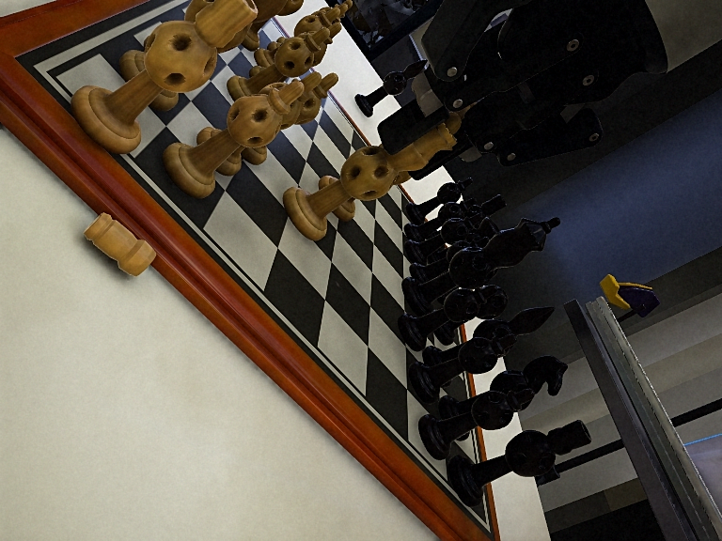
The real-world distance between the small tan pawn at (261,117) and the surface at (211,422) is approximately 12.3 cm.
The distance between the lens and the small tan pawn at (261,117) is 24.4 cm.
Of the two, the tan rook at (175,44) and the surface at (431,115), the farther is the surface at (431,115).
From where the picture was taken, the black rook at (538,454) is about 32.3 cm away.
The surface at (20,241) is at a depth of 18.8 cm.
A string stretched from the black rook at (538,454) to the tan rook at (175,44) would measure 26.8 cm.
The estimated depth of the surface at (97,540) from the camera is 15.9 cm.
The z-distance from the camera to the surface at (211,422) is 21.9 cm.
